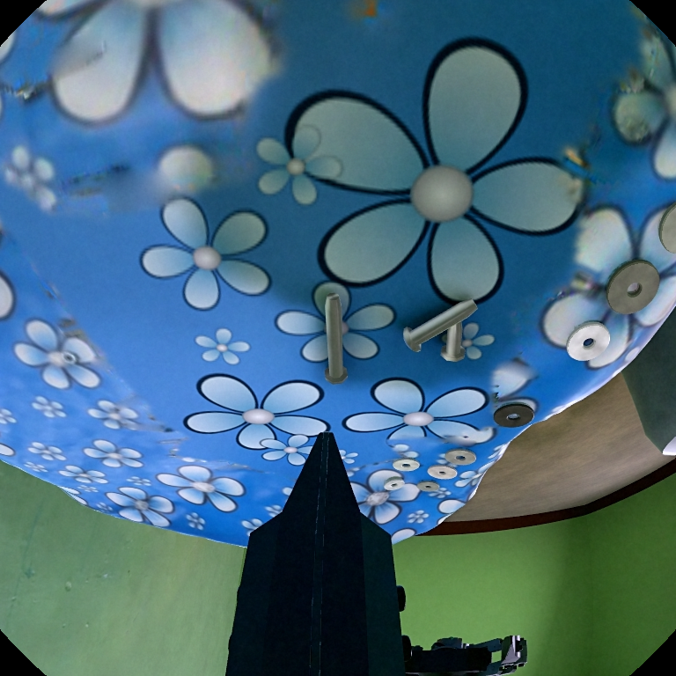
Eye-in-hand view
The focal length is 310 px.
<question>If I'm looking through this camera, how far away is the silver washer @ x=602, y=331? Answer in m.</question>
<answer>0.073 m</answer>
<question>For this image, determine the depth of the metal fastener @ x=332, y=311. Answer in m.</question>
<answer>0.083 m</answer>
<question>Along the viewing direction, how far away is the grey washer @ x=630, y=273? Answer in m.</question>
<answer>0.057 m</answer>
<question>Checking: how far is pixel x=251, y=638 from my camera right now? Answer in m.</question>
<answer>0.027 m</answer>
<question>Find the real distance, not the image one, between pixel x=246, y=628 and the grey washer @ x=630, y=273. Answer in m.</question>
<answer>0.115 m</answer>
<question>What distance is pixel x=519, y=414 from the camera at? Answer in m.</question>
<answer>0.112 m</answer>
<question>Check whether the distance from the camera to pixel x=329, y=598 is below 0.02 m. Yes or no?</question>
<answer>No</answer>
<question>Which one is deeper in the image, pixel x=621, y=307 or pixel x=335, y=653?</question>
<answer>Pixel x=621, y=307</answer>
